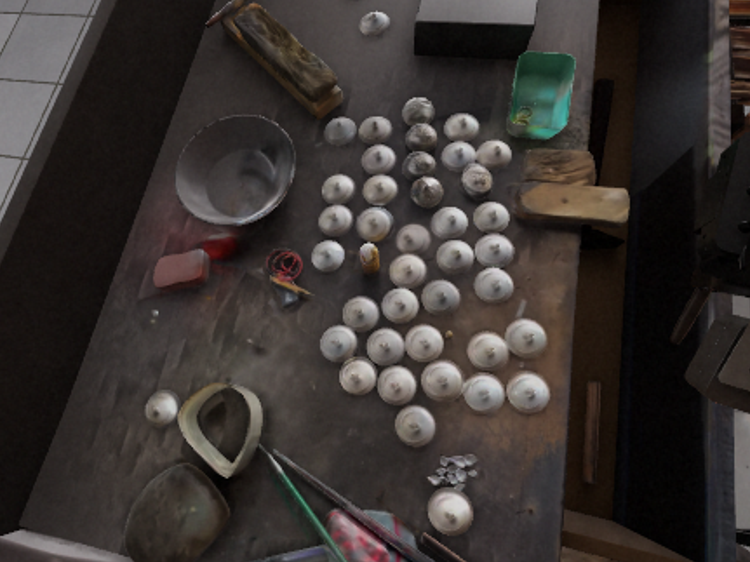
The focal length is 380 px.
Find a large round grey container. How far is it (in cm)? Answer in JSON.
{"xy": [234, 167], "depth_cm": 36.1}
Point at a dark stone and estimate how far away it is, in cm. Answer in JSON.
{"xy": [155, 529], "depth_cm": 26.1}
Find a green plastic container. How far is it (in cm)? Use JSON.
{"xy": [554, 89], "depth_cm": 33.5}
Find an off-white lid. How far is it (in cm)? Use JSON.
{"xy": [481, 355], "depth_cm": 28.4}
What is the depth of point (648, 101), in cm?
44.6
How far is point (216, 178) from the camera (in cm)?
36.1
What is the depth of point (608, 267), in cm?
43.2
